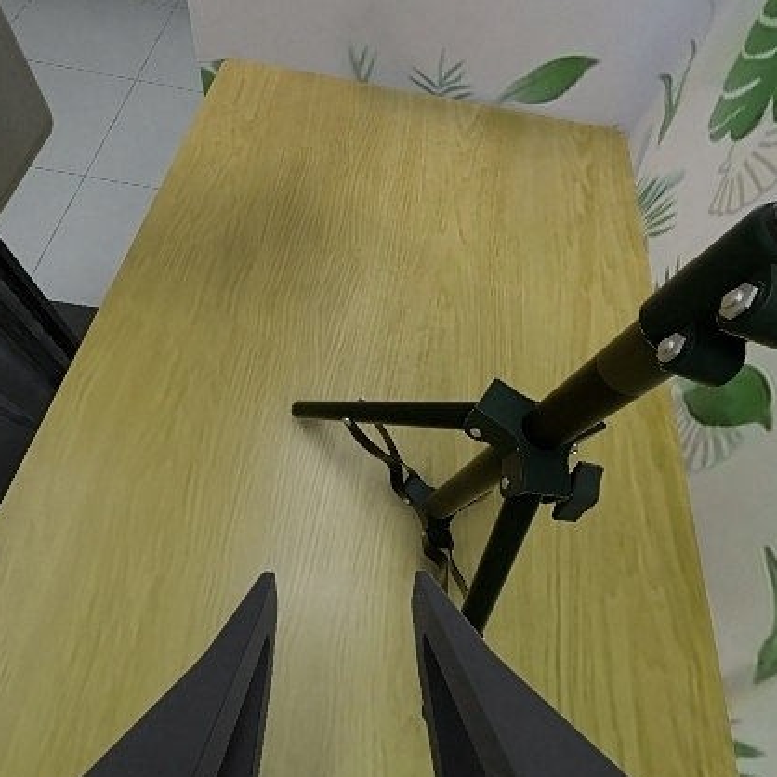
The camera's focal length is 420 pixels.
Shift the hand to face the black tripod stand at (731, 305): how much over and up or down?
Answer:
Right: 9.4 centimeters, up: 6.8 centimeters.
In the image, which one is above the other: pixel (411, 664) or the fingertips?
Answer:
The fingertips.
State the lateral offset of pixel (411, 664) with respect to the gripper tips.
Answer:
Right: 5.6 centimeters.
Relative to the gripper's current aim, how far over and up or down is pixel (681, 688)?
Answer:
Right: 27.3 centimeters, down: 24.8 centimeters.
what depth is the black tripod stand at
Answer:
About 10.1 centimeters.
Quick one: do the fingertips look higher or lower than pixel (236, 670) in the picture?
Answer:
Higher.
